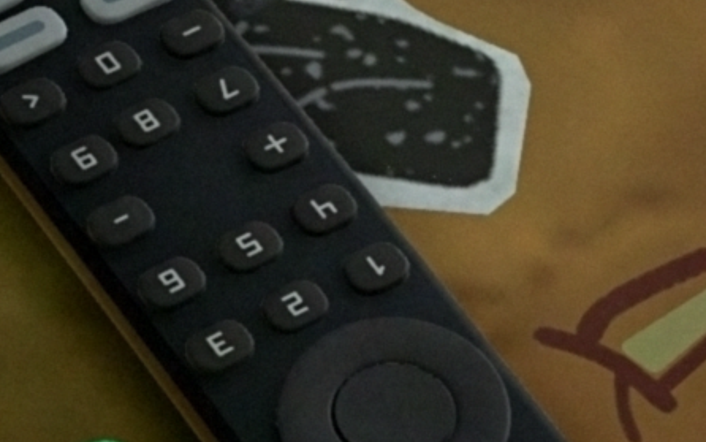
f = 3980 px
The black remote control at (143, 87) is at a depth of 508 mm.
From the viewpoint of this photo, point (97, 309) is 507 mm away.
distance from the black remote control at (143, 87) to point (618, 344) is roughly 69 mm
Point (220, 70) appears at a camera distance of 509 mm.
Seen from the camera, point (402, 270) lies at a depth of 491 mm.
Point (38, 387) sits 499 mm from the camera.
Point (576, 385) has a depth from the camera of 504 mm.
